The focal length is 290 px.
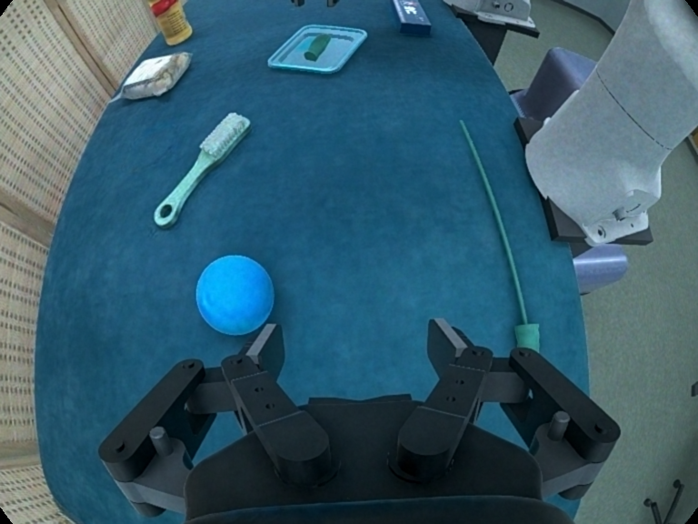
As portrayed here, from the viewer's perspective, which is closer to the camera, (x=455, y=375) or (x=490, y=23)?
(x=455, y=375)

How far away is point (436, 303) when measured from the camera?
24.9 cm

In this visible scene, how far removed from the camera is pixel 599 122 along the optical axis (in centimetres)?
17.4

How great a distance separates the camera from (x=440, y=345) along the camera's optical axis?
12.4 cm

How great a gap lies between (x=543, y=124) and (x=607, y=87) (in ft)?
0.535

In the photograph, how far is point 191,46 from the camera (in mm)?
410

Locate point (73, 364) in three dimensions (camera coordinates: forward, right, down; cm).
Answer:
(22.8, -33.3, 12.4)

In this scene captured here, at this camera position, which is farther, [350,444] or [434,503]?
[350,444]

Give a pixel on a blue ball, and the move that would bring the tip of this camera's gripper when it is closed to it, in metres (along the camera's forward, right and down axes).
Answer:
[226, 304], offset (0.042, -0.088, -0.010)

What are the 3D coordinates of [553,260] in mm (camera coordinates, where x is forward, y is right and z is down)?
(259, 216, -1)

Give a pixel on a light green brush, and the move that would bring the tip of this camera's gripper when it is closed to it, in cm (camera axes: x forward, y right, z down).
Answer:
(221, 150), offset (14.6, -14.8, -16.5)

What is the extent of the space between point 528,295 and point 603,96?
0.203m

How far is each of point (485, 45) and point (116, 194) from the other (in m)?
0.763

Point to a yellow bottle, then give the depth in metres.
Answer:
(170, 13), 0.349 metres

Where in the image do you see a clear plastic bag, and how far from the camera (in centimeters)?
(144, 79), 33.0 centimeters

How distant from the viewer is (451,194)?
28.4cm

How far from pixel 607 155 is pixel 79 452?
2.141 ft

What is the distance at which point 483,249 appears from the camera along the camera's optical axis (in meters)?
0.264

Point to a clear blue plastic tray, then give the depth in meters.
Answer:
(293,48), 0.374 meters

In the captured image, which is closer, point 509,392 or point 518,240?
point 509,392

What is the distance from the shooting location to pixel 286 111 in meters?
0.327

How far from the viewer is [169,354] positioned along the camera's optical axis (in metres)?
0.236
